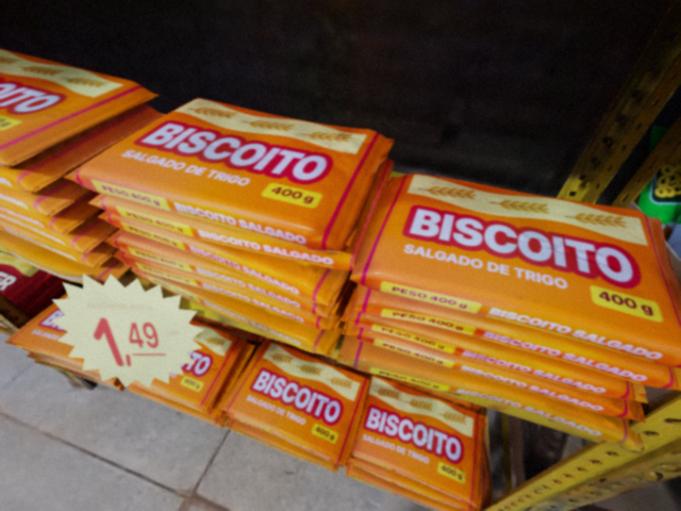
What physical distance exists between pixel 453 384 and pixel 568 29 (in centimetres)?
40.0

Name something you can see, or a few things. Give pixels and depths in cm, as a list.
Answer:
- pale yellow star price tag [153, 330]: 34.0 cm
- orange biscuit packet [574, 398]: 23.9 cm

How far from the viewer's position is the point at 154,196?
229 millimetres

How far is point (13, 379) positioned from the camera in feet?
2.783

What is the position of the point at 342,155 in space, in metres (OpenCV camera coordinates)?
(0.001, -0.080, 0.265)

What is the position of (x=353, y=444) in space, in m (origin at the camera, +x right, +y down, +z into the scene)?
(0.021, 0.301, 0.528)

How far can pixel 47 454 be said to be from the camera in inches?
29.19

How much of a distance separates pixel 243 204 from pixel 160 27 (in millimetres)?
473

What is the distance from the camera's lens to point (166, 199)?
228mm

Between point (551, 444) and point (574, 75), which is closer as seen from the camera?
point (574, 75)

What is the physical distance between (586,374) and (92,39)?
80.1 cm

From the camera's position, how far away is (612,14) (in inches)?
13.62

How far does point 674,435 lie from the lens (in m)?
0.239

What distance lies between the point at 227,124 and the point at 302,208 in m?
0.129

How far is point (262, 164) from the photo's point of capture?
25.0 cm

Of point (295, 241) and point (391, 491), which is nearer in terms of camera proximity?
point (295, 241)

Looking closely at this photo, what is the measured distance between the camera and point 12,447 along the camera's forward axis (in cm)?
74.8

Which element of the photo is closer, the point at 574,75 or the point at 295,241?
the point at 295,241
